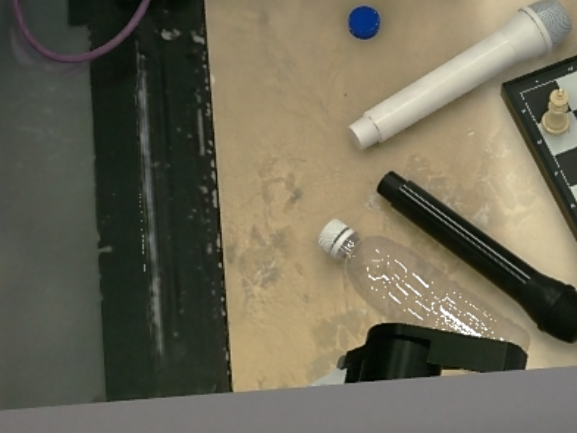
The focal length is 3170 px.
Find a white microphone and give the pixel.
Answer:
[444, 85]

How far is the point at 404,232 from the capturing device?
2.887 metres

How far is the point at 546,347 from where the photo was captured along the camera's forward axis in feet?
9.302

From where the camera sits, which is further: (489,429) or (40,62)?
(40,62)

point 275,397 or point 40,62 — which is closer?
point 275,397

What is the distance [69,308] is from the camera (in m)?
2.847

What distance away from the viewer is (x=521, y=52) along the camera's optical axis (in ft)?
9.622

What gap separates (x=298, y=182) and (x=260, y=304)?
12.8 centimetres

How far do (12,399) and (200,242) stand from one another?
22.6 centimetres

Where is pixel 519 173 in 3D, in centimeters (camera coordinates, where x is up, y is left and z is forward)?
(3.9, -21.2, 291.3)

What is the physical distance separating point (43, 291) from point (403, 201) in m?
0.334

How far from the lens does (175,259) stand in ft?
9.423

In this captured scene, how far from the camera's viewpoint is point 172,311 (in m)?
2.849

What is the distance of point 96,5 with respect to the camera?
2987 mm

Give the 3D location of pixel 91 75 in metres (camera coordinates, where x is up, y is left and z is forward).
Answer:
(0.131, 0.183, 2.953)

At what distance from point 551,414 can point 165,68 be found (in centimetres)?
118.0

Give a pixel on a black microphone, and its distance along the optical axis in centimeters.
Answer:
(541, 294), 281.0 centimeters

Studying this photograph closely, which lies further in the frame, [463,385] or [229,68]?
[229,68]

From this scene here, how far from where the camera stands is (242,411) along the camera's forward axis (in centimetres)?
179.6
